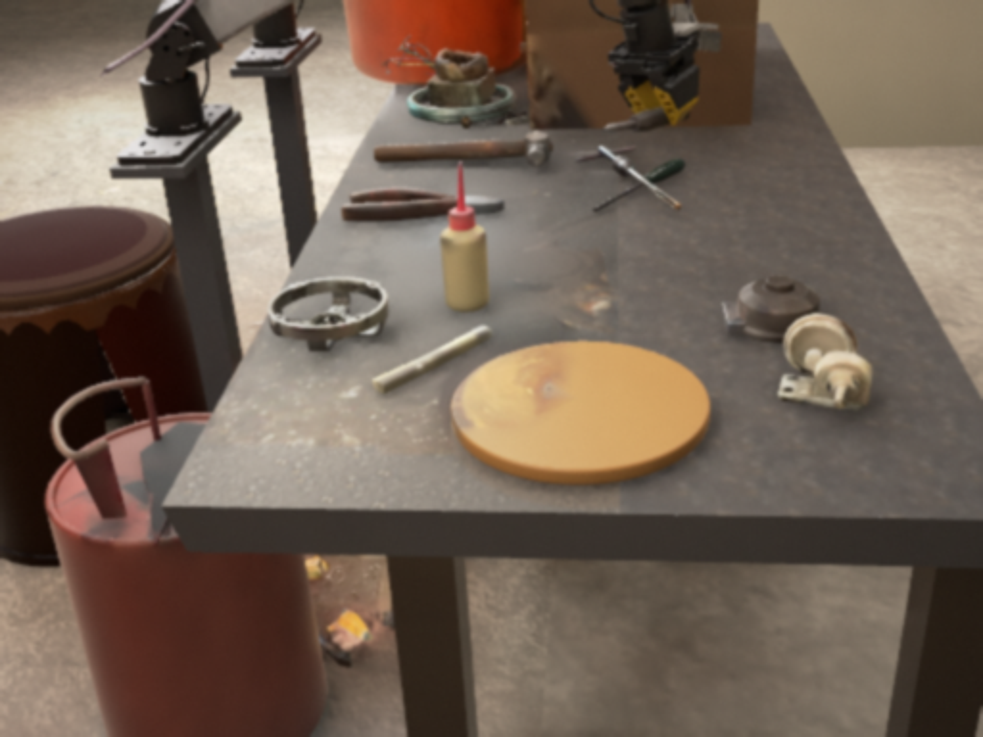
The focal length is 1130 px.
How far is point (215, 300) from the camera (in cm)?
134.2
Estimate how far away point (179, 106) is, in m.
1.226
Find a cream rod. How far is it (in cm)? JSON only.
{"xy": [396, 375], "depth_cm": 93.3}
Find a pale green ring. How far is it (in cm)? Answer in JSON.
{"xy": [496, 106], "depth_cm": 160.9}
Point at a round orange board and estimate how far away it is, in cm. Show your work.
Pixel: (601, 430)
Edge pixels: (451, 413), (709, 413)
Size in the image = 709 − 451 = 258 px
Physical size ≈ 19.6 cm
Depth = focal length × physical size / size in the image = 1130 × 19.6 / 258 = 85.8 cm
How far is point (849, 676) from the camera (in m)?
1.254
